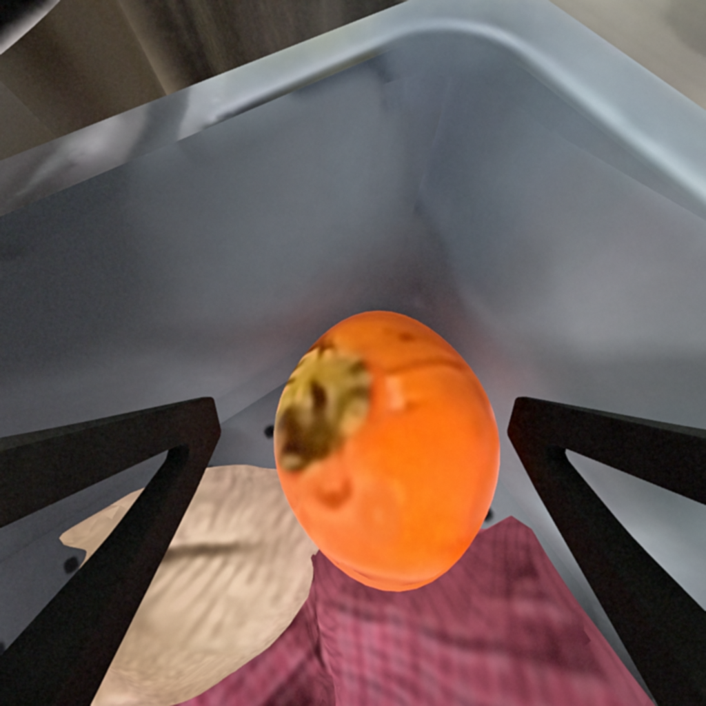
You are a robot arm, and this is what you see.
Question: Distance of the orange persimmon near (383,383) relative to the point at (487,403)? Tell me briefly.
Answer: 33 mm or so.

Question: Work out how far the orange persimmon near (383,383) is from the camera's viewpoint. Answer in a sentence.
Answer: That's 71 mm.

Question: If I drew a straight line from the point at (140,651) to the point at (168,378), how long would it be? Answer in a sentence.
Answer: My estimate is 80 mm.

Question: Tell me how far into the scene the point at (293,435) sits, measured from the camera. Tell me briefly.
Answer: 68 mm or so.

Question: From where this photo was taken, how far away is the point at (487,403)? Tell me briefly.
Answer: Depth: 75 mm.

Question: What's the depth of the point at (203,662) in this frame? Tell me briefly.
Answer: About 79 mm from the camera.

